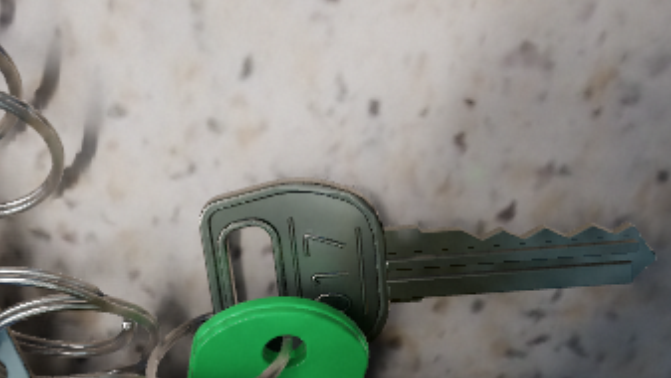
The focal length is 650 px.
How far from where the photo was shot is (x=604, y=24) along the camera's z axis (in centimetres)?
7.5

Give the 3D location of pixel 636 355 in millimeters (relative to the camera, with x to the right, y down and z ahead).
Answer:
(39, 21, 92)

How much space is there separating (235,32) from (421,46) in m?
0.021

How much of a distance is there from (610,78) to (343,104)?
0.030 meters

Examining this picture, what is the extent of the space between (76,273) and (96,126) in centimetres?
2.1

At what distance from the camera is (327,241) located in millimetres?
82

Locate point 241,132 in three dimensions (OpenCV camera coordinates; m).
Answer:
(-0.012, -0.007, 0.079)

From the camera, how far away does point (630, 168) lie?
0.082m

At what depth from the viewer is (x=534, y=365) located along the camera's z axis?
9.3 centimetres

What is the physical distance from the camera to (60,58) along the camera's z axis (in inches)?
2.92

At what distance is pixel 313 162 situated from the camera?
80 mm

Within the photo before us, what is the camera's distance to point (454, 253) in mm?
83

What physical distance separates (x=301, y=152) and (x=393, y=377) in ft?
0.114

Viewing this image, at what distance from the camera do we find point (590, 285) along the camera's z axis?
8.5 centimetres
